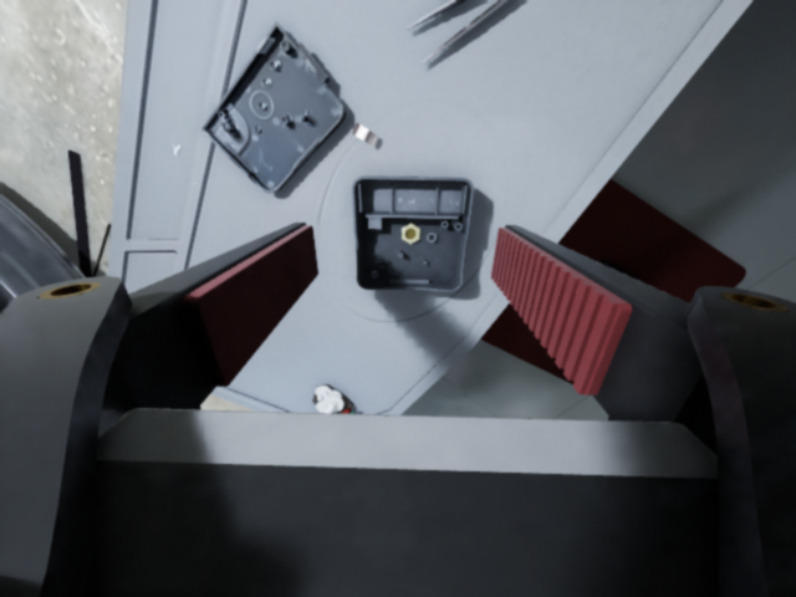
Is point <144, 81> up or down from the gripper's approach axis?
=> In the gripper frame, pointing straight at point <144, 81> requires the gripper to move up.
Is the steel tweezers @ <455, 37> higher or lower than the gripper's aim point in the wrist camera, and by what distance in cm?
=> Offset is 8.0 centimeters up.
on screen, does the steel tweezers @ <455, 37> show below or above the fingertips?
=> The steel tweezers @ <455, 37> appears above the fingertips in the picture.
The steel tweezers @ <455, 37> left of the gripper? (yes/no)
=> no
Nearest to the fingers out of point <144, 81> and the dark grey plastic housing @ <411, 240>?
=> The dark grey plastic housing @ <411, 240> — that one's closer.
